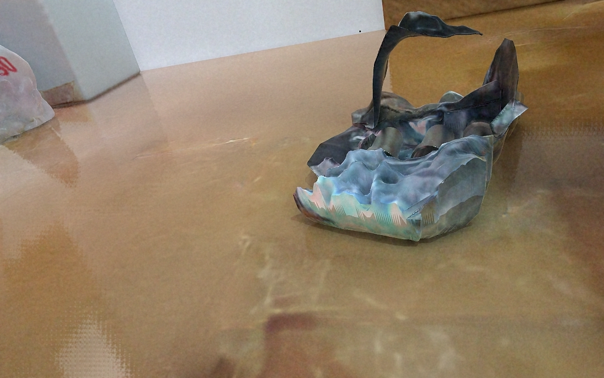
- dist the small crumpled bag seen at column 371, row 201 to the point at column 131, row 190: 32.6 centimeters
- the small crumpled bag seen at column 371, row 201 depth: 31.5 centimeters
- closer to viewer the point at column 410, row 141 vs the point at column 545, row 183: the point at column 545, row 183
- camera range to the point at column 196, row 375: 26.0 centimeters
